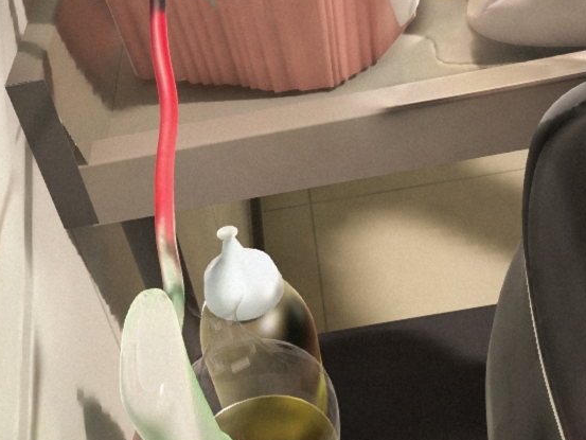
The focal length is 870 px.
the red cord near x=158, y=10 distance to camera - 427 millimeters.
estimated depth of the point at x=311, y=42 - 575 millimeters.
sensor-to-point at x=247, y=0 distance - 559 millimeters.
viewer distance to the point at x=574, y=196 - 410 millimeters.
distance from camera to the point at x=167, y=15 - 597 millimeters.
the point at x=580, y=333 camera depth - 348 millimeters.
